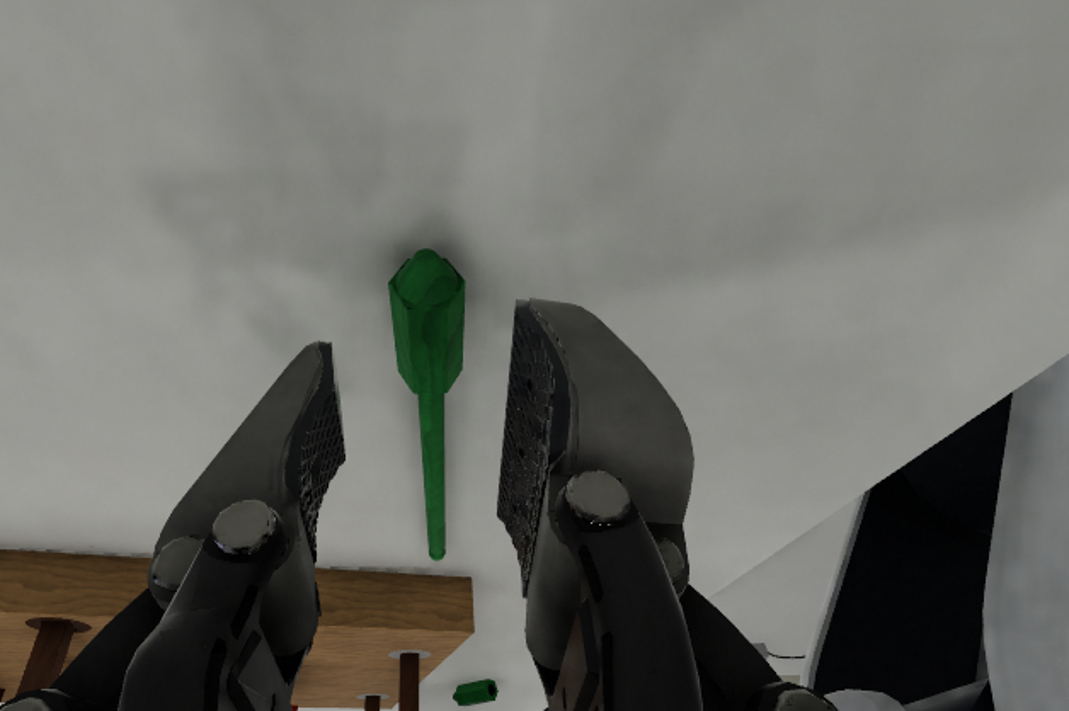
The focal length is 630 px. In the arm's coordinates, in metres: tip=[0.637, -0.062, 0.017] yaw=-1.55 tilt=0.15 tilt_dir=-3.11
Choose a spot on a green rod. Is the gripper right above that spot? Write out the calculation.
Green rod: at (423, 361)
Where the gripper would land: (423, 299)
Offset right in the picture: about 0.000 m
Offset up in the picture: about -0.022 m
Picture right, in the arm's axes = (cos(yaw), sin(yaw)) = (cos(-1.55), sin(-1.55)) = (0.021, -1.000)
Picture up, in the arm's axes = (-sin(yaw), cos(yaw)) = (1.000, 0.021)
Move = offset right * picture right + offset up * picture up = 0.000 * (0.021, -1.000) + (-0.022) * (1.000, 0.021) = (-0.022, 0.000) m
Target = tip + move = (0.637, -0.062) + (-0.022, 0.000) = (0.615, -0.062) m
Distance to move = sqrt((-0.022)^2 + 0.000^2) = 0.022 m
Lined up (within 0.02 m)? 0.022 >= 0.02, so no
